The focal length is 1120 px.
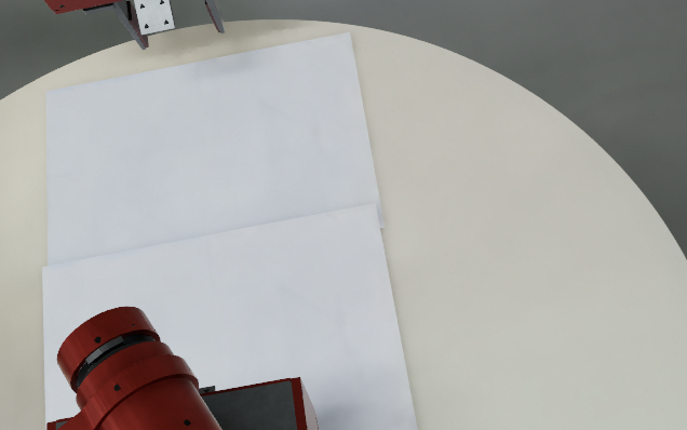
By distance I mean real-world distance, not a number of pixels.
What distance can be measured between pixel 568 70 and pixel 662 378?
1018mm

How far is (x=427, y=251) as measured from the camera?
36.43 inches

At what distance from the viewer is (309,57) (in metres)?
1.028

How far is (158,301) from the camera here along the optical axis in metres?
0.930

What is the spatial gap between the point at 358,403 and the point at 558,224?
0.221 meters

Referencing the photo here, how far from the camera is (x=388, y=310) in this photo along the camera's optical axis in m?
0.901

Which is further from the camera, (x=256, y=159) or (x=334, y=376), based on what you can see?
(x=256, y=159)

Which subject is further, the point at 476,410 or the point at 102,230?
the point at 102,230

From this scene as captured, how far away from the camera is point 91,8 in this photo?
899mm

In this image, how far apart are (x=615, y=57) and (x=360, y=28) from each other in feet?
2.860

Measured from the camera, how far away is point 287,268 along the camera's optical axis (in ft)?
3.046

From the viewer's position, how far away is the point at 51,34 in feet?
6.462

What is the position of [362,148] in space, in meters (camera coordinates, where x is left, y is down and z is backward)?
(-0.016, -0.058, -0.976)

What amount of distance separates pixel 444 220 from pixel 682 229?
32.37 inches

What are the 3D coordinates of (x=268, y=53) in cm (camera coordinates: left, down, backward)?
(6.9, -14.9, -103.5)

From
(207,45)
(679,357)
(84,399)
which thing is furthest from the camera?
(207,45)

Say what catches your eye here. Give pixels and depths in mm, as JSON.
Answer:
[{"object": "white paper sheet", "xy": [246, 144], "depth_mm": 992}]

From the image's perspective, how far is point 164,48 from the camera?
41.61 inches
